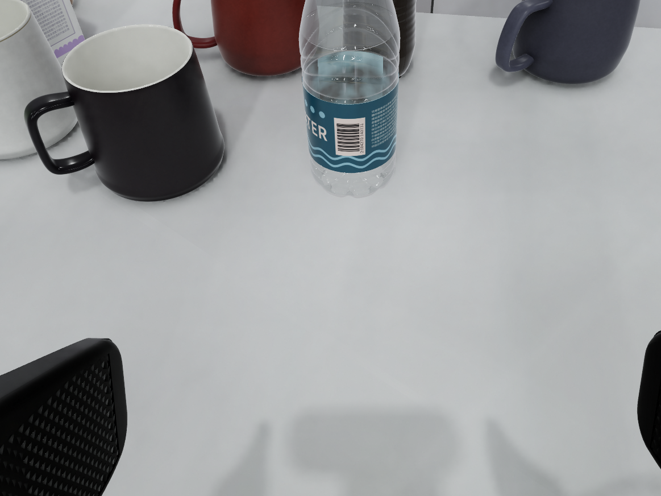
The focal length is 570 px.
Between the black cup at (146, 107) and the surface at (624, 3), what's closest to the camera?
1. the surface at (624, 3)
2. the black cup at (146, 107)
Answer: 2. the black cup at (146, 107)
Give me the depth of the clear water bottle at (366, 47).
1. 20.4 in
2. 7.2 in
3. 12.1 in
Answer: 3. 12.1 in
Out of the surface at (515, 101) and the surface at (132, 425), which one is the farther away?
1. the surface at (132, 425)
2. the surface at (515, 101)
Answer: 2. the surface at (515, 101)
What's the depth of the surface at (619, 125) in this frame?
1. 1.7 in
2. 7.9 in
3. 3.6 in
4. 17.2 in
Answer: 4. 17.2 in
